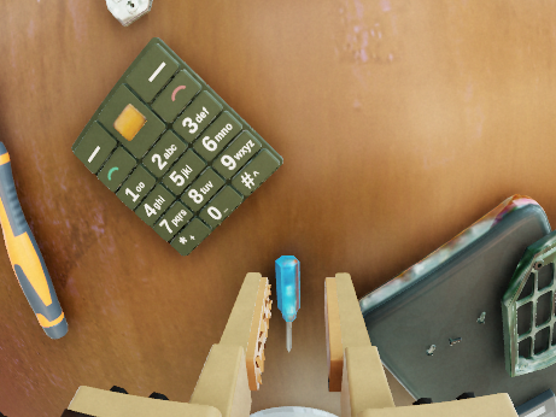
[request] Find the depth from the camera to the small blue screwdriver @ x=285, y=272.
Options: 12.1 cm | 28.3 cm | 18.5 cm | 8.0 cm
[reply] 12.1 cm
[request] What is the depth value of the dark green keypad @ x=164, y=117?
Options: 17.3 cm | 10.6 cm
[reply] 10.6 cm
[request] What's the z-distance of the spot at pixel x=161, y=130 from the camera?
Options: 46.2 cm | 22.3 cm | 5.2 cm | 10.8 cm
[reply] 10.8 cm
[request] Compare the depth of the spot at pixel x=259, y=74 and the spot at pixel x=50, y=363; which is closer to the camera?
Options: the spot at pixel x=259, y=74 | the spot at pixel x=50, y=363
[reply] the spot at pixel x=259, y=74
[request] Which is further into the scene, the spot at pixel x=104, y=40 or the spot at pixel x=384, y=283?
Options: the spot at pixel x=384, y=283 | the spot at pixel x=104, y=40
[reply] the spot at pixel x=384, y=283
